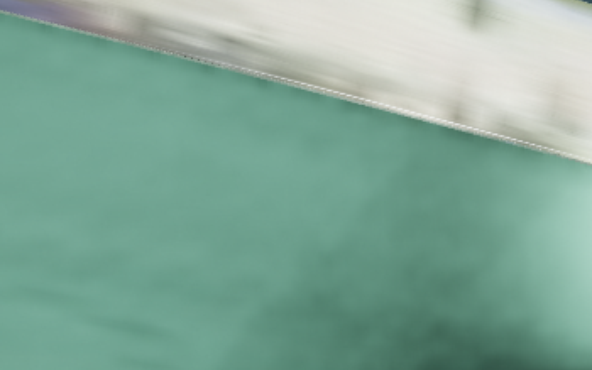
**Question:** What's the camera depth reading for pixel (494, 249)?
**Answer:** It's about 0.383 metres away.

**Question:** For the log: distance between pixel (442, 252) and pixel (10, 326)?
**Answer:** Around 0.122 metres.

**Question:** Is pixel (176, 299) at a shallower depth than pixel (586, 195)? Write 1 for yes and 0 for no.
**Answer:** 1

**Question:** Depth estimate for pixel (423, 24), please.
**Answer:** That's 0.363 metres.

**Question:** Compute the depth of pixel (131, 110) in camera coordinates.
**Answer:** Maybe 0.330 metres.

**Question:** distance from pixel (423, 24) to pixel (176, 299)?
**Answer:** About 0.099 metres, straight-line.

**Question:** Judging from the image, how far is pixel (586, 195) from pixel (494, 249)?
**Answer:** About 0.035 metres.

